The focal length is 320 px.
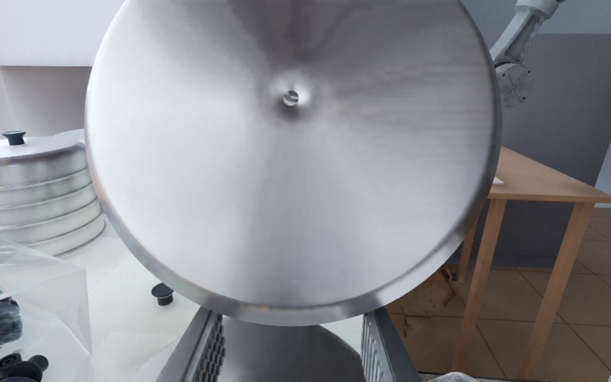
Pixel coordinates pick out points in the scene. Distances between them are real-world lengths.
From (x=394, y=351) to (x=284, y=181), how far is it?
0.061m

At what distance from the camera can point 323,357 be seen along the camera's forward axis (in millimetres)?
188

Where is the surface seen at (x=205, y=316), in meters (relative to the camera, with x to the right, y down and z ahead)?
(-0.035, 0.043, 0.111)

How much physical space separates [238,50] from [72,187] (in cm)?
44.1

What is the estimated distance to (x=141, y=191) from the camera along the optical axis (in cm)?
10.3

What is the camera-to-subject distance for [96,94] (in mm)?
107

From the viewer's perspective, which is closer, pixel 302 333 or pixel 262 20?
pixel 262 20

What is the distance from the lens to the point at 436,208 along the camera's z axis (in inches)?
4.00

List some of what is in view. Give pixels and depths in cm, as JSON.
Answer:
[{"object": "steel lid", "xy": [315, 186], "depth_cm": 10.2}, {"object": "metal lid", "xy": [79, 204], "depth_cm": 44.7}, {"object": "black knob", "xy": [164, 291], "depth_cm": 34.6}]

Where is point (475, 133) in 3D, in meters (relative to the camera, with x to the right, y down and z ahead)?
(0.055, -0.019, 0.104)

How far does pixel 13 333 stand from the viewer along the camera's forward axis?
294mm

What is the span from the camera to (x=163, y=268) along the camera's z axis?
10.1 cm

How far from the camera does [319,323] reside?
0.346 feet

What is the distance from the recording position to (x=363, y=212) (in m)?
0.101

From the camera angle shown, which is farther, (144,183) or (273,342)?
(273,342)

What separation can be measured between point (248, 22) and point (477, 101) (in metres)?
0.081

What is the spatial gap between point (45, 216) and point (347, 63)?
1.541 feet
